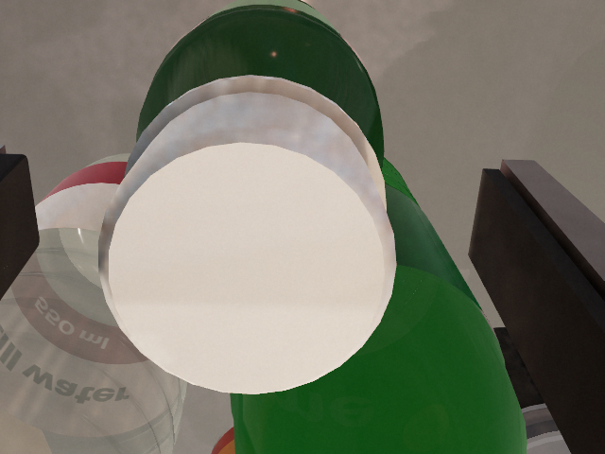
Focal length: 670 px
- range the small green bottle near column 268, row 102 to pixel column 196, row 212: 1.6 cm
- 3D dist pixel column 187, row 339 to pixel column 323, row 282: 1.5 cm
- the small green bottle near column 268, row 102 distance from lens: 7.2 cm
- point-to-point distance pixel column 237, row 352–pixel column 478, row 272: 3.2 cm
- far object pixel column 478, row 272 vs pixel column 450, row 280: pixel column 450, row 280
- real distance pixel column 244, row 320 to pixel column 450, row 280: 6.9 cm
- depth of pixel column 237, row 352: 6.9 cm
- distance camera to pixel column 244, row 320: 6.7 cm
